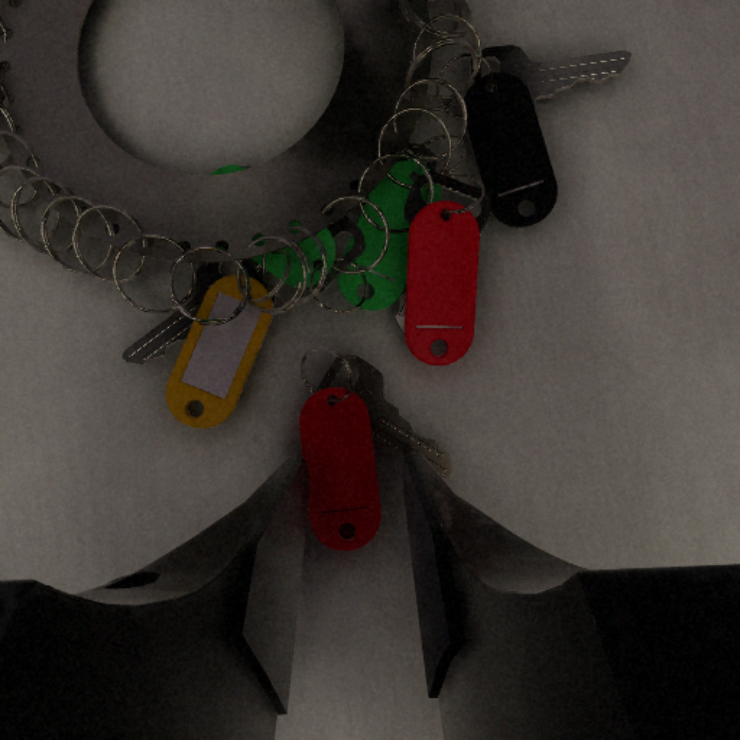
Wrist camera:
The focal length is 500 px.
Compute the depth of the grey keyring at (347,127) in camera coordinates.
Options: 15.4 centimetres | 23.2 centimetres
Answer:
15.4 centimetres
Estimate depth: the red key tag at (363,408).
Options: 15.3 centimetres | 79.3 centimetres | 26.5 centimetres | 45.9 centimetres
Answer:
15.3 centimetres
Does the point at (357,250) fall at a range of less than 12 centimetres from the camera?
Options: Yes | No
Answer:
No
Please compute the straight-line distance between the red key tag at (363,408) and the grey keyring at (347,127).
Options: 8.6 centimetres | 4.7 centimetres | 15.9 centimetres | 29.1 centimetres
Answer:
8.6 centimetres
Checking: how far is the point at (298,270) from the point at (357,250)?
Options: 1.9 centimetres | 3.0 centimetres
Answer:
1.9 centimetres
